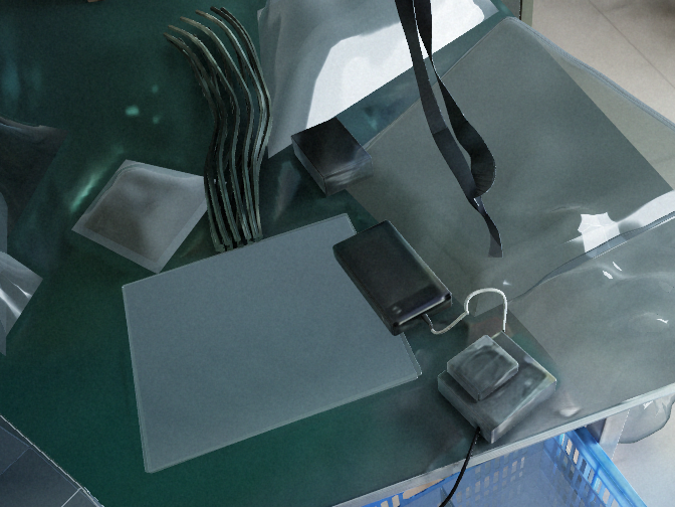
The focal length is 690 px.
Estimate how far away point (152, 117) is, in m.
1.133
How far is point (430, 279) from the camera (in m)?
0.826
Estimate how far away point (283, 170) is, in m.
1.017
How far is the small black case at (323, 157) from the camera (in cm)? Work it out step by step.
Actual span ~ 8.1 cm
Edge pixels: (307, 170), (353, 135)
Span in pixels = sqrt((353 - 307)**2 + (170 - 135)**2) = 58 px
Distance = focal length * actual span / span in pixels = 690 * 8.1 / 58 = 96.4 cm
